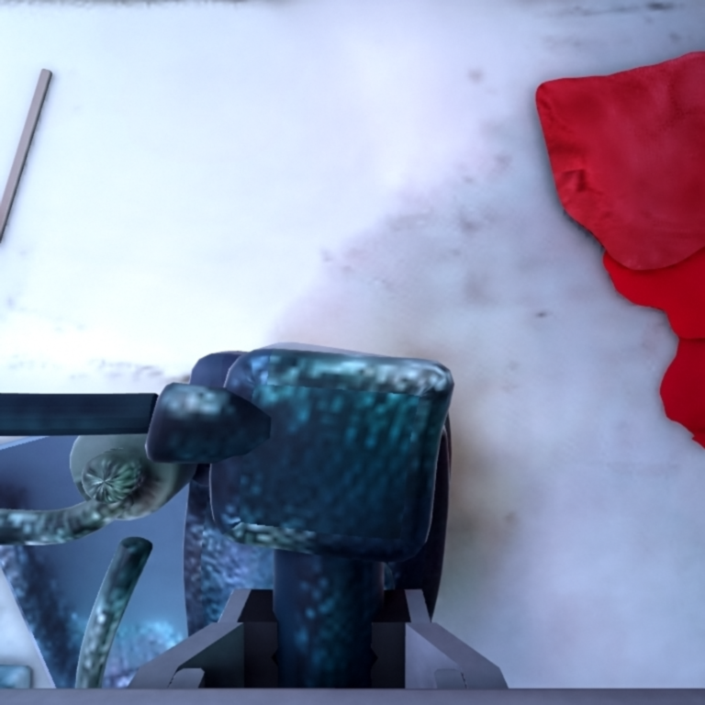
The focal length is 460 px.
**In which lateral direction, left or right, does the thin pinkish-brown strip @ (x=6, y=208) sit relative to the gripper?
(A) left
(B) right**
A

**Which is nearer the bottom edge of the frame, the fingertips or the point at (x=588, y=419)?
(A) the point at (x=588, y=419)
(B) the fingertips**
B

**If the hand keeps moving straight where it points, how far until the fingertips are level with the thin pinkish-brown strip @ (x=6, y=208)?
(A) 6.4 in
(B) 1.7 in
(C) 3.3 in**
A

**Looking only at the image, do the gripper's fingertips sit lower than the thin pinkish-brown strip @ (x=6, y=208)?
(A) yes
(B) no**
A

